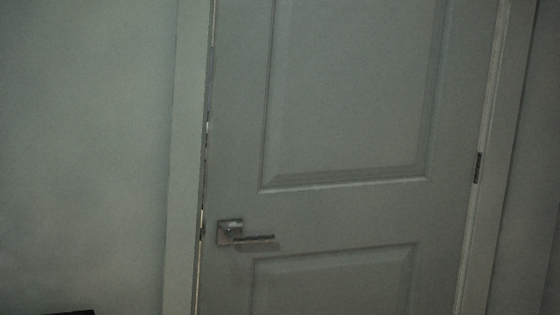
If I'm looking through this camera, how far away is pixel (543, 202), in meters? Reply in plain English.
About 3.38 metres from the camera.
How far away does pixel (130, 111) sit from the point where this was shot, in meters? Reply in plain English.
Roughly 2.87 metres.
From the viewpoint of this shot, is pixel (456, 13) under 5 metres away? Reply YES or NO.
YES.
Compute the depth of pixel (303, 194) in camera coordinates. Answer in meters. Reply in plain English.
Close to 3.09 metres.
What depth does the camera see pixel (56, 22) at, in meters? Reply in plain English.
That's 2.73 metres.
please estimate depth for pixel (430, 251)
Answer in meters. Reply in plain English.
Around 3.31 metres.
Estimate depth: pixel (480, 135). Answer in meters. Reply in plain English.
Pixel (480, 135) sits about 3.23 metres away.
